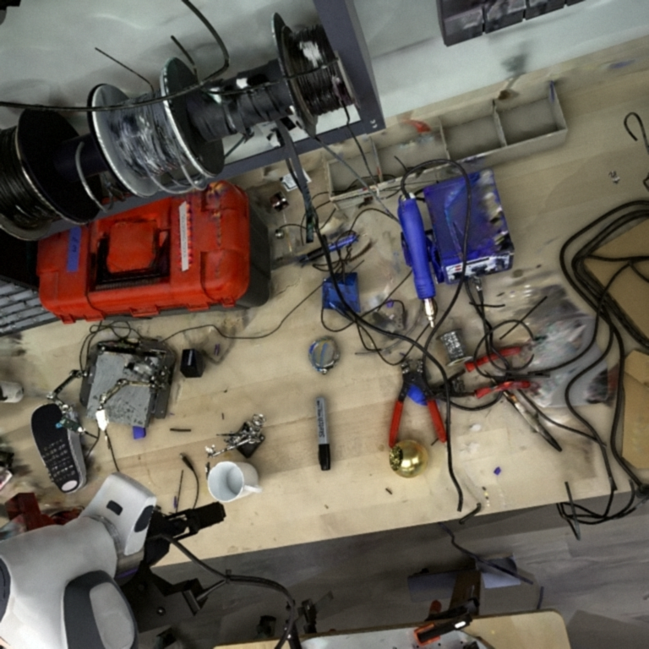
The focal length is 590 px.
* **depth of the red handled pliers at column 411, row 379:** 110.8 cm
* **measured depth of the parts tray at column 484, row 133:** 117.2 cm
* **direct distance the parts tray at column 484, row 133–the spot at pixel column 183, row 488:** 93.8 cm
* **the white mug at column 230, row 476 camera range:** 116.8 cm
* **the spot at pixel column 183, row 488 depth value:** 120.3 cm
